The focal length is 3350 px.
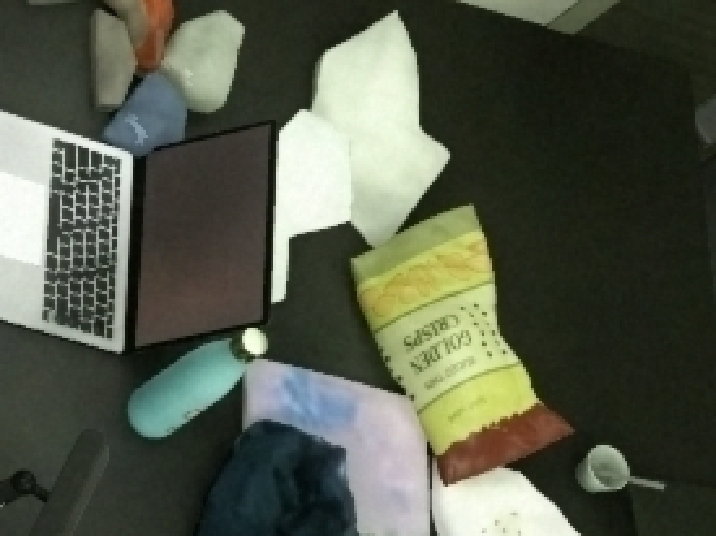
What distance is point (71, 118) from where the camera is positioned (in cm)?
434.4

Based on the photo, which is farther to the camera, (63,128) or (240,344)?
(63,128)

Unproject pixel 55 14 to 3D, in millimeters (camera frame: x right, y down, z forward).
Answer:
(-395, -332, 4398)

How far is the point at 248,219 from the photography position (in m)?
4.246

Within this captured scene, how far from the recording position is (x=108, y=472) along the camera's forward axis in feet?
13.634

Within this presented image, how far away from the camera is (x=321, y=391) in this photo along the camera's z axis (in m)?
4.378

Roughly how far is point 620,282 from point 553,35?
0.392 metres

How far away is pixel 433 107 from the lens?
15.450 ft

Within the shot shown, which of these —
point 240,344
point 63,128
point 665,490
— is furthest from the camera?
point 665,490

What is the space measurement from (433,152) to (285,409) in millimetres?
501

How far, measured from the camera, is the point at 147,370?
4.251 m

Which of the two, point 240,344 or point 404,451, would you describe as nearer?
point 240,344

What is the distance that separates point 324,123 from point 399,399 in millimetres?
406

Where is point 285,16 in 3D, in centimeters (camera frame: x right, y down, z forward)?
(-10.0, -34.6, 462.1)

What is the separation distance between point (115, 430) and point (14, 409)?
0.142 metres

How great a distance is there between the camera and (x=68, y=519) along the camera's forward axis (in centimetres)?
345.3

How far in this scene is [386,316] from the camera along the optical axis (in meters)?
4.436
